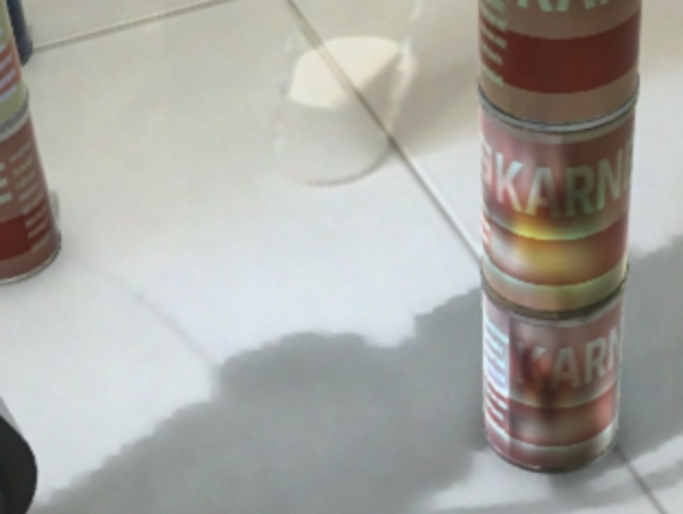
what is distance of the surface at (x=610, y=371) to the camera
In centimeters, please. Number only.

63.8

What's the range from the camera to the surface at (x=557, y=329), in centimeters? Number only.

61.2

does the surface at (x=16, y=9) sit closer to the lens than the red can @ (x=555, y=362) does
True or false?

False.

Tell me how far it is between the red can @ (x=555, y=362) and the surface at (x=610, y=343). In centimeters, please. Number only.

2.2

